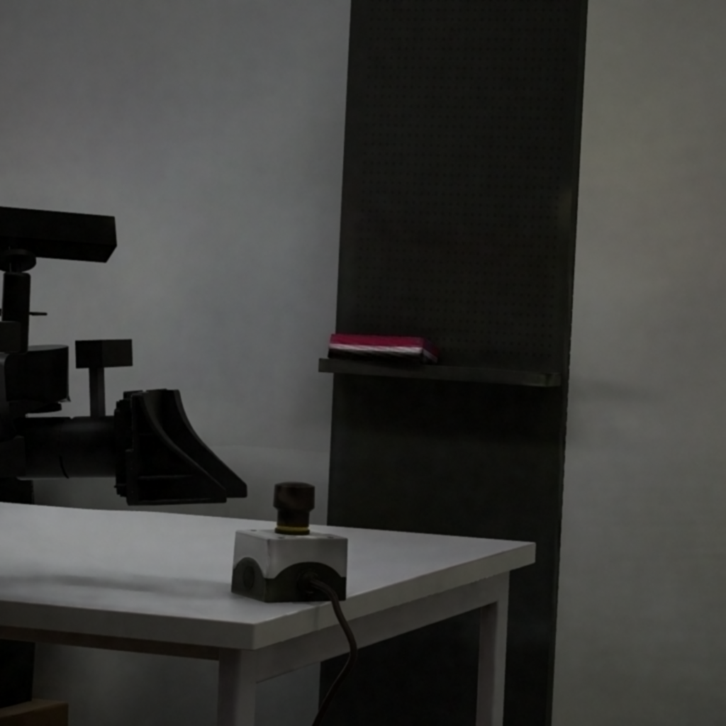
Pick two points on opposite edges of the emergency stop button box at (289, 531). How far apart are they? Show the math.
Real span ≈ 10.9 cm
Opposite edges: (288, 602), (291, 481)
Span in the image = √((291 - 288)² + (602 - 481)²) = 121 px
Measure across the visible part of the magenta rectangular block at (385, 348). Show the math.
Real span ≈ 13.9 cm
Opposite edges: (329, 345), (438, 352)
Span in the image = √((438 - 329)² + (352 - 345)²) = 109 px
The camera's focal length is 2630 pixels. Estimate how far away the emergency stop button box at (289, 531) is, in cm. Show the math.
Distance = focal length · real span / span in the image = 2630 · 10.9 / 121 = 236.9 cm
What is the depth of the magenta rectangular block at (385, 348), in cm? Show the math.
Distance = focal length · real span / span in the image = 2630 · 13.9 / 109 = 335.4 cm
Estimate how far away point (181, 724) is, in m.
3.44
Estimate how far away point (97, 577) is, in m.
2.45
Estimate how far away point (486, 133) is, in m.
3.24
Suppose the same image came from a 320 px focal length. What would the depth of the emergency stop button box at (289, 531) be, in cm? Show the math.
Distance = focal length · real span / span in the image = 320 · 10.9 / 121 = 28.8 cm
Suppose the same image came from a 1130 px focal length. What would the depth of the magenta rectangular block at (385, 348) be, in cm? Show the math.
Distance = focal length · real span / span in the image = 1130 · 13.9 / 109 = 144.1 cm
